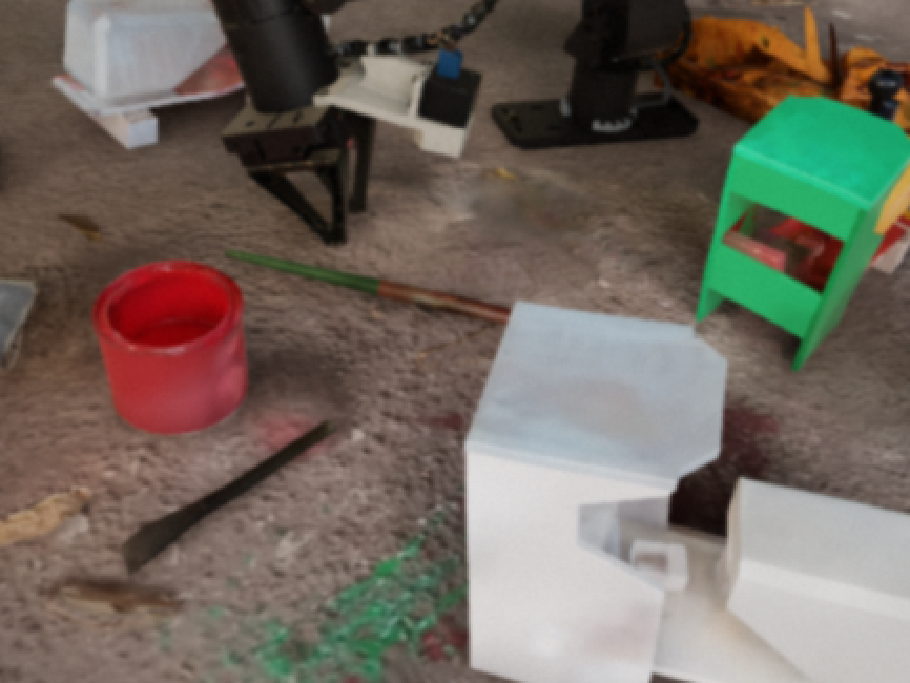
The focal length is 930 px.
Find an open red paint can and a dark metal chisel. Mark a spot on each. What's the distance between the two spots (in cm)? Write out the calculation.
Open red paint can: pixel (200, 341), depth ≈ 50.5 cm
Dark metal chisel: pixel (152, 545), depth ≈ 47.1 cm
Difference across the image ≈ 10.1 cm
Depth difference = 50.5 - 47.1 = 3.4 cm
Total distance = sqrt(difference across the image^2 + depth difference^2) = sqrt(10.1^2 + 3.4^2) = 10.7 cm
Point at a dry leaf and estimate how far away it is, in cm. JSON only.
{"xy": [74, 501], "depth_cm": 48.9}
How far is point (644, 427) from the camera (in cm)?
35.5
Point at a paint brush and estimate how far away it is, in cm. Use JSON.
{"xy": [368, 284], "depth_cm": 65.0}
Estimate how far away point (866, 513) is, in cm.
40.9
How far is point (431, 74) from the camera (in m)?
0.543
